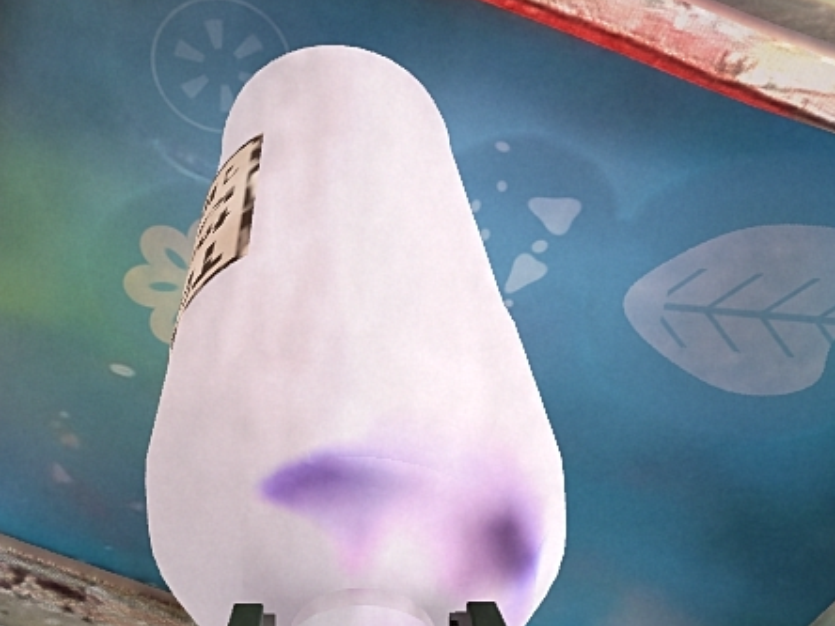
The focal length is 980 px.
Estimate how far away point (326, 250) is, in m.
0.202
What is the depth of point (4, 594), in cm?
53.5
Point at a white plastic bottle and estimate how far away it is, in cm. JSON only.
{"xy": [414, 489], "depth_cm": 15.9}
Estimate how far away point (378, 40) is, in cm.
39.3
